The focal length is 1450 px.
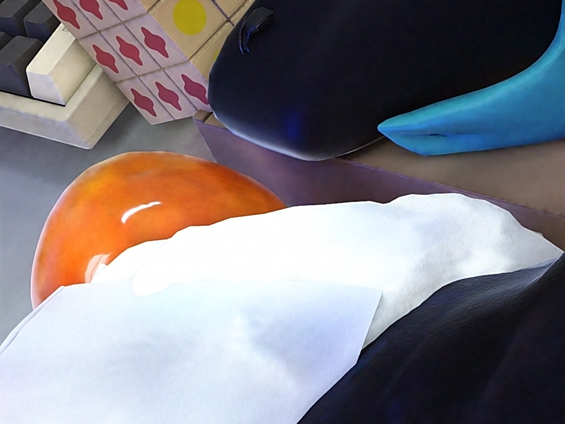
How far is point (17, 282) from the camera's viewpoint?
0.485m

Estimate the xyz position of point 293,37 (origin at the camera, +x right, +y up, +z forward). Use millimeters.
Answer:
(3, 47, 392)

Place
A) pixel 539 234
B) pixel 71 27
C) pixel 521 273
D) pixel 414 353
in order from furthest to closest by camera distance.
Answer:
pixel 71 27 > pixel 539 234 > pixel 521 273 > pixel 414 353

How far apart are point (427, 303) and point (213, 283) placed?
4.6 cm

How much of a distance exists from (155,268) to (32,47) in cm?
20.0

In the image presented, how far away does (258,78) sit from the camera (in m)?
0.402

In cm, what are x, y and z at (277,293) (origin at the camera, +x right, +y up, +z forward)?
(-0.1, -1.7, 30.9)

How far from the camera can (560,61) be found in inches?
14.72

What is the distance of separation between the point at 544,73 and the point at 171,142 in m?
0.171

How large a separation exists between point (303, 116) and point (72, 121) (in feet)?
0.373

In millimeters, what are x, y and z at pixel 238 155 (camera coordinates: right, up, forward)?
(-14, 18, 456)

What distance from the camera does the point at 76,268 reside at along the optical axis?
0.359 meters

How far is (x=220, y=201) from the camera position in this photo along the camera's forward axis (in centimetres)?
36.3

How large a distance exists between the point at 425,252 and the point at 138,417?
73 millimetres

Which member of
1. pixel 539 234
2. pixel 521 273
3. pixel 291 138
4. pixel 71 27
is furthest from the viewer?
pixel 71 27

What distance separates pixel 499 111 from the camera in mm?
382

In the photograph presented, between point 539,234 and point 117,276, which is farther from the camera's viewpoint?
point 539,234

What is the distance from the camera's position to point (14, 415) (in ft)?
0.982

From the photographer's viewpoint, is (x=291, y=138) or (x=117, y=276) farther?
(x=291, y=138)

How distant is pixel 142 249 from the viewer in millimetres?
329

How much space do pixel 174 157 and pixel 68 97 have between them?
4.58 inches

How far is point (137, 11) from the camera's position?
43.5 cm

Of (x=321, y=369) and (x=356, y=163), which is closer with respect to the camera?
(x=321, y=369)
